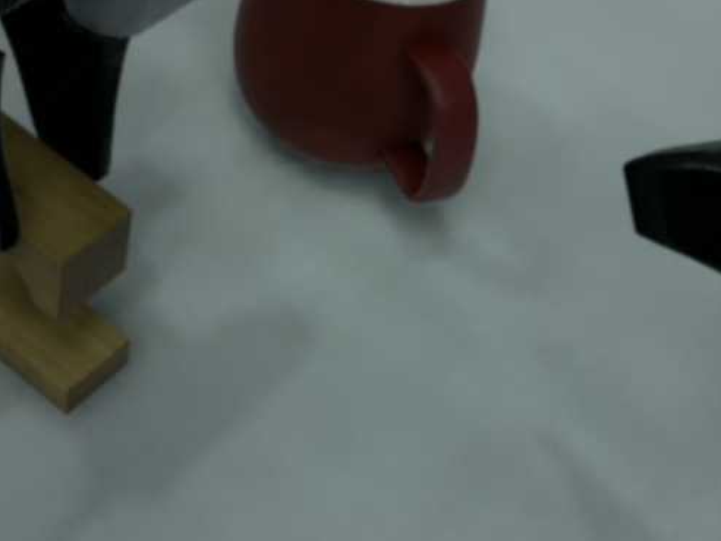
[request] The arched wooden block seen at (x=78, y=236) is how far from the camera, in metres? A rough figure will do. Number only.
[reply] 0.36
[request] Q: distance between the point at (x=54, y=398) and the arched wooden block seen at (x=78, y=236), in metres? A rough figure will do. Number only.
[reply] 0.06
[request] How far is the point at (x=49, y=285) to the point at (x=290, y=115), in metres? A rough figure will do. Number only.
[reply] 0.13
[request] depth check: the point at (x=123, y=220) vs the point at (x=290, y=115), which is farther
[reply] point at (x=290, y=115)
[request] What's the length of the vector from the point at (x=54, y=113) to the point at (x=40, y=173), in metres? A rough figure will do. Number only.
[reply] 0.02
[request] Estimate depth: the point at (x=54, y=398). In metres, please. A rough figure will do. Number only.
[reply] 0.40
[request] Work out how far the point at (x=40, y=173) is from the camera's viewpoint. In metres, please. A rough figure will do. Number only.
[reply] 0.37
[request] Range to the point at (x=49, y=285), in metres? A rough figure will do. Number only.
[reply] 0.36
